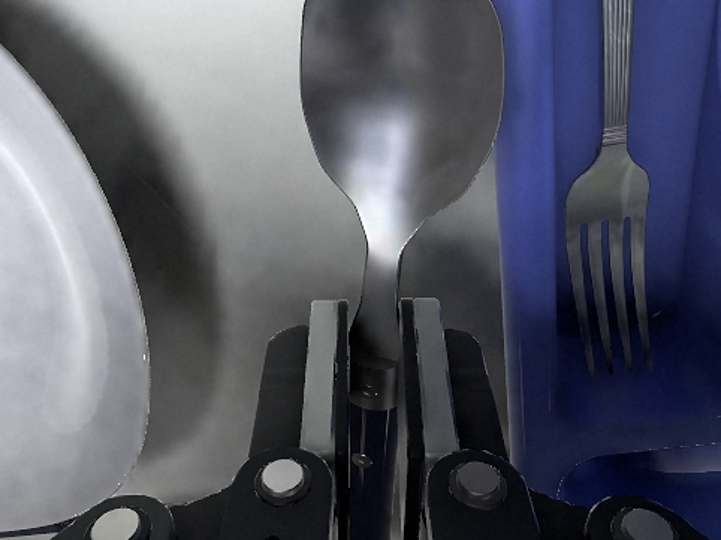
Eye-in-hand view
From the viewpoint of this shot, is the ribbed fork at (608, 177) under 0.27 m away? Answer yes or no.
yes
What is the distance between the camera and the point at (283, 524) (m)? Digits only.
0.07
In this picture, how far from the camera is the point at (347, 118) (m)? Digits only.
0.10
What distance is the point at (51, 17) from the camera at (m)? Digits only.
0.18
